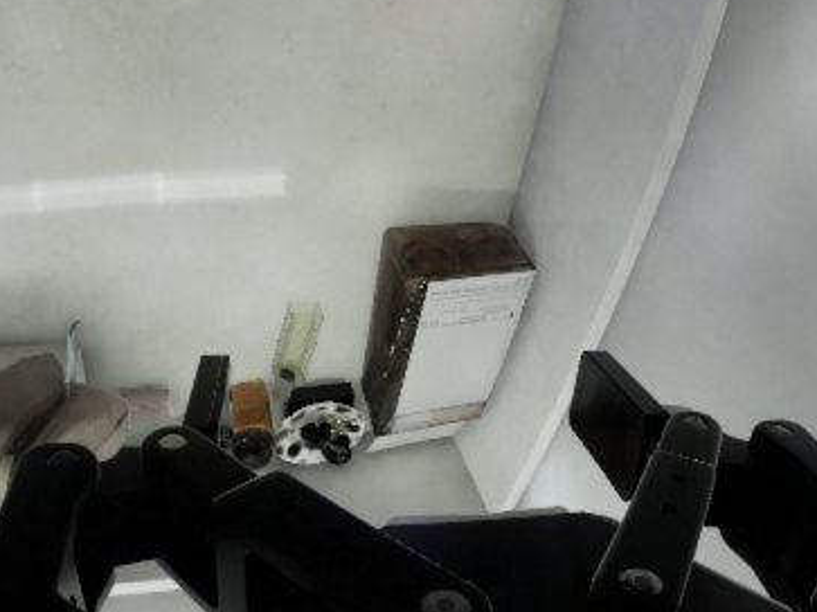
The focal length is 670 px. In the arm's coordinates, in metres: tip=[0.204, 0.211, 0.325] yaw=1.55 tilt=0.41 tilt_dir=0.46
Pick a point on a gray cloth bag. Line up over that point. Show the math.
Gray cloth bag: at (57, 415)
Spot straight below the gripper: (234, 9)
Gap right in the picture ≈ -0.161 m
Gap up in the picture ≈ -0.256 m
Picture right, in the arm's axes = (cos(yaw), sin(yaw)) = (cos(1.55), sin(1.55)) = (0.021, 1.000)
Picture up, in the arm's axes = (-sin(yaw), cos(yaw)) = (-1.000, 0.021)
Move = gap right * picture right + gap up * picture up = -0.161 * (0.021, 1.000) + (-0.256) * (-1.000, 0.021) = (0.253, -0.166) m
New position = tip + move = (0.204, 0.211) + (0.253, -0.166) = (0.457, 0.045) m
Length of the move = sqrt(0.253^2 + (-0.166)^2) = 0.303 m
Already lined up (within 0.02 m)? 0.303 >= 0.02, so no
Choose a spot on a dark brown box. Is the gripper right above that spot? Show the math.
Dark brown box: at (500, 239)
Spot straight below the gripper: (234, 9)
Gap right in the picture ≈ 0.227 m
Gap up in the picture ≈ -0.201 m
Picture right, in the arm's axes = (cos(yaw), sin(yaw)) = (cos(1.55), sin(1.55)) = (0.021, 1.000)
Picture up, in the arm's axes = (-sin(yaw), cos(yaw)) = (-1.000, 0.021)
Move = gap right * picture right + gap up * picture up = 0.227 * (0.021, 1.000) + (-0.201) * (-1.000, 0.021) = (0.206, 0.223) m
New position = tip + move = (0.204, 0.211) + (0.206, 0.223) = (0.410, 0.434) m
Length of the move = sqrt(0.206^2 + 0.223^2) = 0.304 m
Lined up (within 0.02 m)? 0.304 >= 0.02, so no
